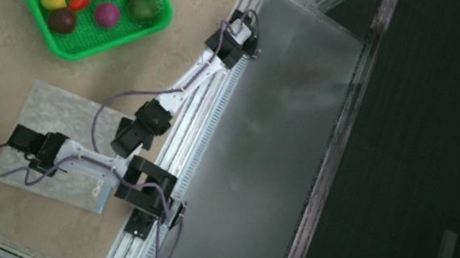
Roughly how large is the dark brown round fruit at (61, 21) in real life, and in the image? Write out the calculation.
Real size ≈ 7.9 cm
Opposite edges: (47, 21), (76, 21)
Size in the image = 76 - 47 = 29 px
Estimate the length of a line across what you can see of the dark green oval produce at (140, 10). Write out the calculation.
Real size ≈ 8.7 cm
Opposite edges: (127, 10), (156, 10)
Size in the image = 156 - 127 = 29 px
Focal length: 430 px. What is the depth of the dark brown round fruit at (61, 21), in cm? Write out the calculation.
Depth = focal length * real size / size in the image = 430 * 7.9 / 29 = 117.1 cm
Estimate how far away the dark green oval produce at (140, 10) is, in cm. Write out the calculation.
Depth = focal length * real size / size in the image = 430 * 8.7 / 29 = 129.0 cm
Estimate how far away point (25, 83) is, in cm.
120.9
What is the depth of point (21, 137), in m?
0.965
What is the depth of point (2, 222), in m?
1.130
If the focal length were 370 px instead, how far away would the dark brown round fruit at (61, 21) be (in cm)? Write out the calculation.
Depth = focal length * real size / size in the image = 370 * 7.9 / 29 = 100.8 cm
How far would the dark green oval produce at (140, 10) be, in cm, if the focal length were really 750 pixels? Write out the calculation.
Depth = focal length * real size / size in the image = 750 * 8.7 / 29 = 225.0 cm
